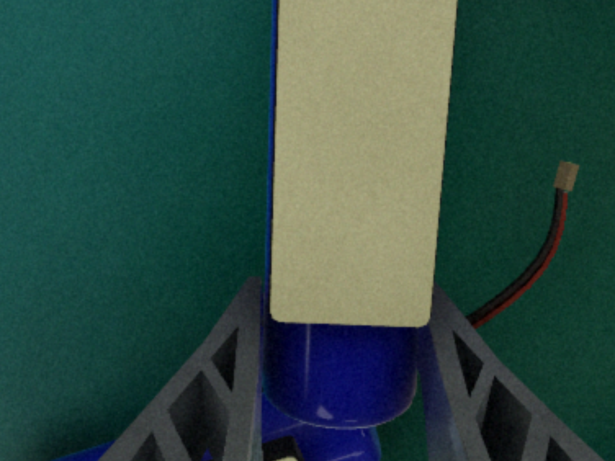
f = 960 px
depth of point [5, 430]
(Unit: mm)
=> 174 millimetres or so.
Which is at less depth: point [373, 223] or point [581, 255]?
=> Should be point [373, 223].
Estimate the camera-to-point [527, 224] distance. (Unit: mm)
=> Looks like 162 millimetres.
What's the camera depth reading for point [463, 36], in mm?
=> The camera is 153 millimetres from point [463, 36].
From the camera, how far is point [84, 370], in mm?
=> Roughly 170 millimetres from the viewpoint.
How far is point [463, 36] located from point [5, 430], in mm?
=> 107 millimetres
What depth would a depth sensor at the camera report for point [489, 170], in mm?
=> It's roughly 160 millimetres from the lens.
